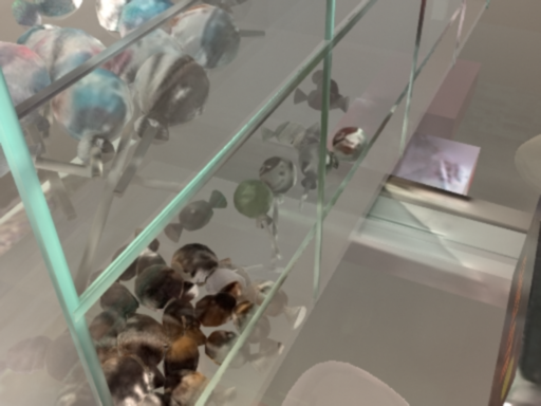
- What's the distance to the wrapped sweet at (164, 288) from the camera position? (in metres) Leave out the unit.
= 0.311
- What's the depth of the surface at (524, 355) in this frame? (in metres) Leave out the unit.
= 0.222
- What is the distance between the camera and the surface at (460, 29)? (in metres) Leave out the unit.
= 0.513
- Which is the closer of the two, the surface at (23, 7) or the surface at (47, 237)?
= surface at (47, 237)
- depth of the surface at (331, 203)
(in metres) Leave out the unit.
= 0.312
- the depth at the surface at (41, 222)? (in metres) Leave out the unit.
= 0.115
